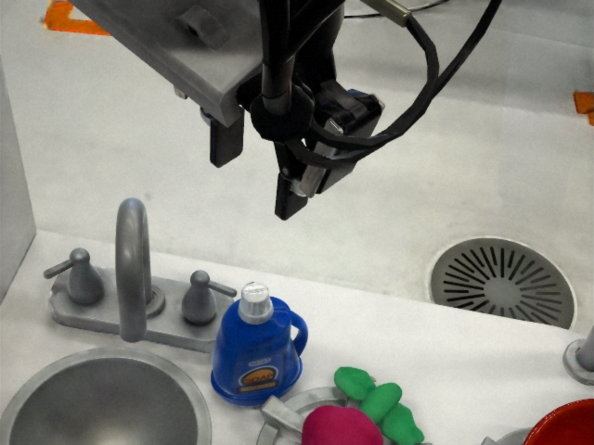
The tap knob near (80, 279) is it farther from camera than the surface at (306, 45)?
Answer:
Yes
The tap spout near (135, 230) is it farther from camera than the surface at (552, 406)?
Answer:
No
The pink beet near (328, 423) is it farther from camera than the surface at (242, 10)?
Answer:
Yes
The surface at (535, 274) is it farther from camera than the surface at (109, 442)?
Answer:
Yes
